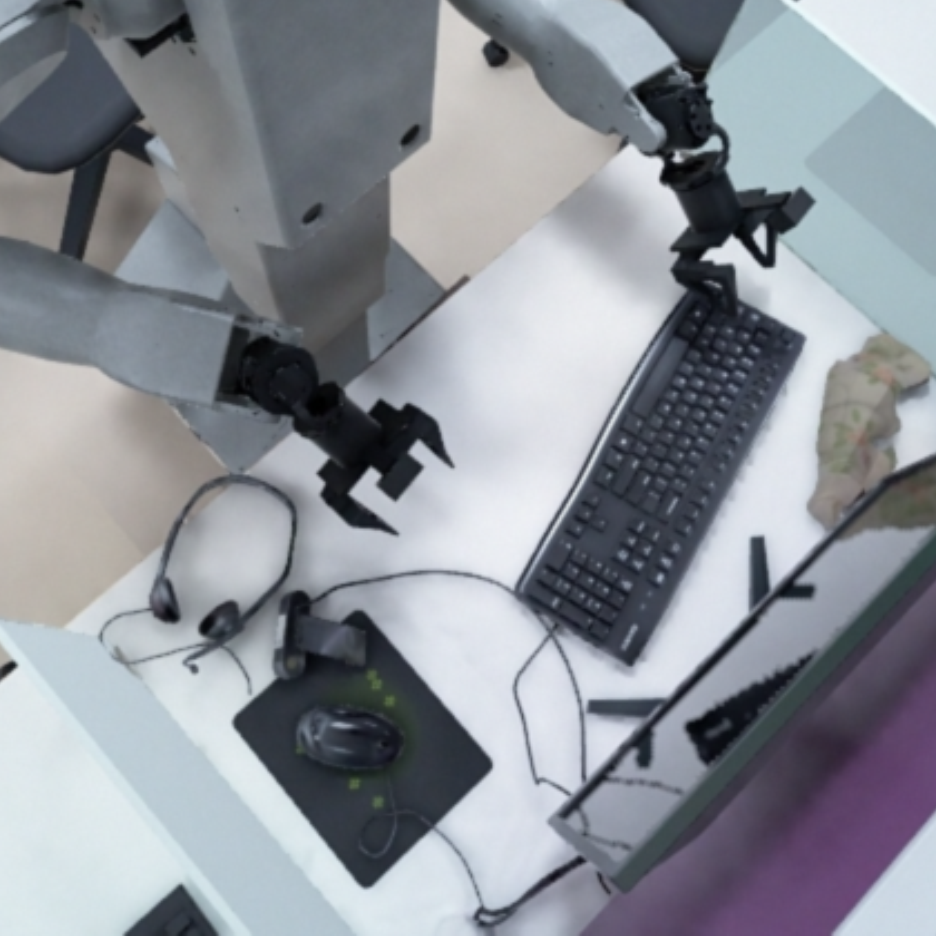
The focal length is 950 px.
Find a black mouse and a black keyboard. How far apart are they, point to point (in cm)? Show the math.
Black mouse: at (326, 736), depth ~ 96.8 cm
Black keyboard: at (620, 582), depth ~ 103.2 cm
Difference across the image ~ 34.7 cm
Depth difference = 103.2 - 96.8 = 6.4 cm
Straight-line distance = sqrt(difference across the image**2 + depth difference**2) = sqrt(34.7**2 + 6.4**2) = 35.3 cm
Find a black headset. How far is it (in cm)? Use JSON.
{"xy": [230, 625], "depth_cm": 99.6}
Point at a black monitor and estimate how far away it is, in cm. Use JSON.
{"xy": [863, 556], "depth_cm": 80.8}
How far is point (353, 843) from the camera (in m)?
0.970
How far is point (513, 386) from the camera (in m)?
1.119
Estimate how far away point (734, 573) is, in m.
1.060
